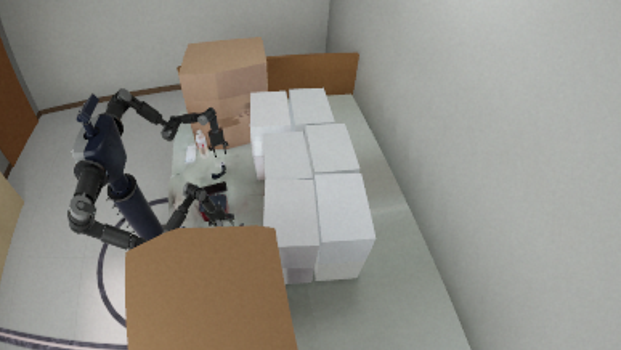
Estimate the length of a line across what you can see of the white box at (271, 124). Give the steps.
True size ≈ 21.4 cm
Opposite edges: (250, 124), (290, 124)
Size in pixels = 290 − 250 = 40 px
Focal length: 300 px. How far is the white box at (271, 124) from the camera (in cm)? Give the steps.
Depth = focal length × true size / size in pixels = 300 × 21.4 / 40 = 160.5 cm
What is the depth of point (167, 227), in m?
1.151
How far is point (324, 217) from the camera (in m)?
1.234
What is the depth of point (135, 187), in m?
1.419
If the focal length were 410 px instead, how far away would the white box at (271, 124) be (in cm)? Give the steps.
Depth = focal length × true size / size in pixels = 410 × 21.4 / 40 = 219.3 cm
